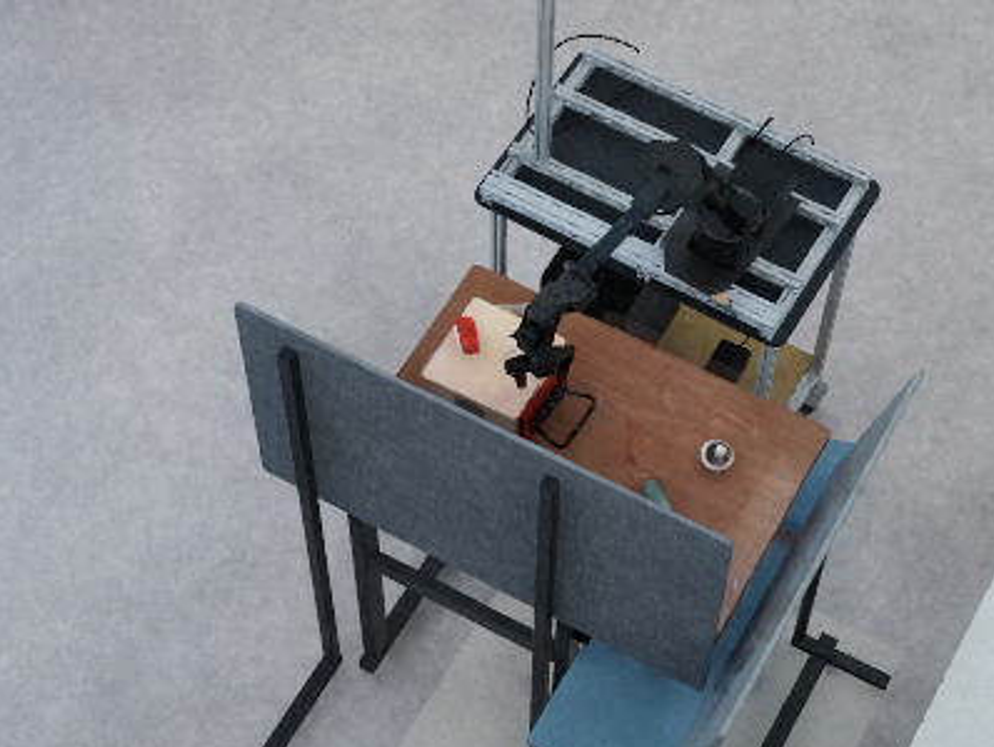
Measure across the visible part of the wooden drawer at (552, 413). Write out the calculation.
Physical size ≈ 8.9 cm
Opposite edges: (529, 399), (579, 431)
Size in the image = √((579 − 529)² + (431 − 399)²) = 59 px
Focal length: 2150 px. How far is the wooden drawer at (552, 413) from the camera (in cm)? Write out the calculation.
Distance from the camera = focal length × physical size / size in the image = 2150 × 8.9 / 59 = 324.3 cm
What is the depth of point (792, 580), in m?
2.96
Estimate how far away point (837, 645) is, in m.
3.73
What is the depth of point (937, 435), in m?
3.95
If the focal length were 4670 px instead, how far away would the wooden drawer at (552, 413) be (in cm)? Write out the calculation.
Distance from the camera = focal length × physical size / size in the image = 4670 × 8.9 / 59 = 704.5 cm
